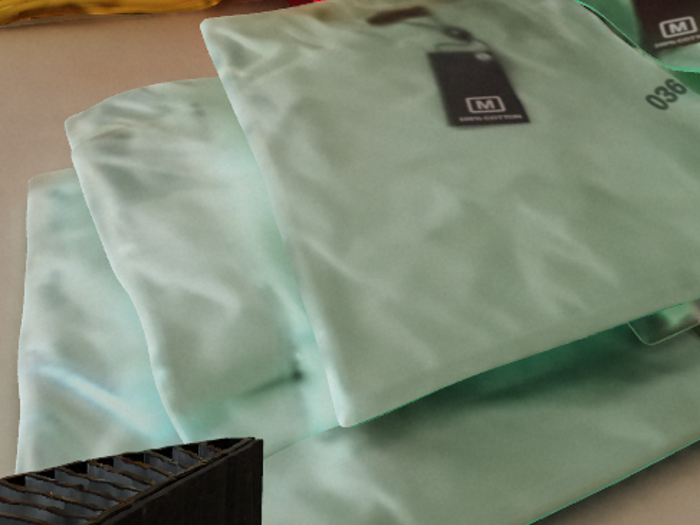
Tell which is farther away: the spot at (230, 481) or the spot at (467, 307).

spot at (467, 307)

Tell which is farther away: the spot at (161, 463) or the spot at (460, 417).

spot at (460, 417)

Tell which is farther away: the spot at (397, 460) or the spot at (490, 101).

spot at (490, 101)

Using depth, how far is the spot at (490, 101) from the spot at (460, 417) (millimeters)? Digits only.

217

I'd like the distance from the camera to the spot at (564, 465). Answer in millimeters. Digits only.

262

